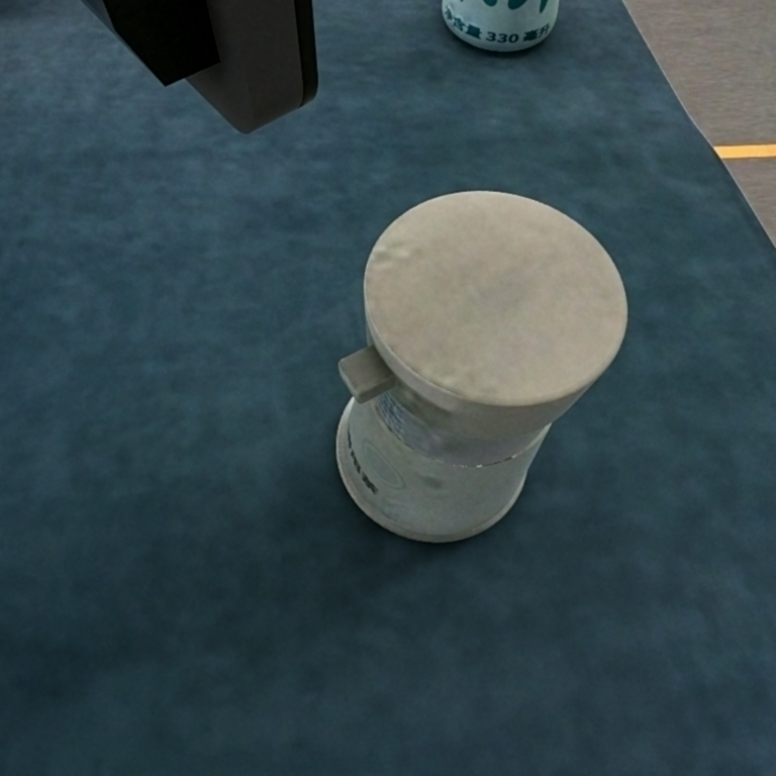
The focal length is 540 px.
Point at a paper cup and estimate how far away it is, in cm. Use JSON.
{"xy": [428, 513], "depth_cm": 17.3}
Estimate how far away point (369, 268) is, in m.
0.112
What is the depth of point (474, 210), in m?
0.121
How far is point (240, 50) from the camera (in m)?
0.040
